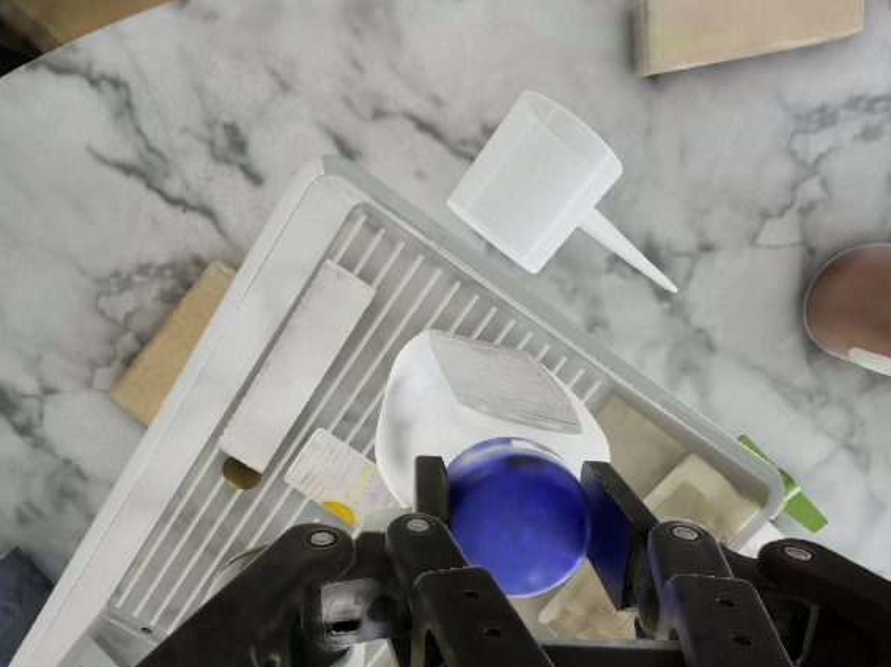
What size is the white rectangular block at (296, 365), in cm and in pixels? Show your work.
Real size ≈ 9.5 cm
Edge pixels: (239, 460), (352, 274)
Apparent size = √((352 - 239)² + (460 - 274)²) = 218 px
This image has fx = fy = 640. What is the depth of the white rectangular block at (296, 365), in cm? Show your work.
Distance from the camera = focal length · real size / apparent size = 640 · 9.5 / 218 = 27.9 cm
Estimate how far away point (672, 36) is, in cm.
23.1
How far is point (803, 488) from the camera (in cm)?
30.2
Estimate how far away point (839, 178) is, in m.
0.26
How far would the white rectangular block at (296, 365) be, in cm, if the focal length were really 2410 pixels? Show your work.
Distance from the camera = focal length · real size / apparent size = 2410 · 9.5 / 218 = 105.0 cm
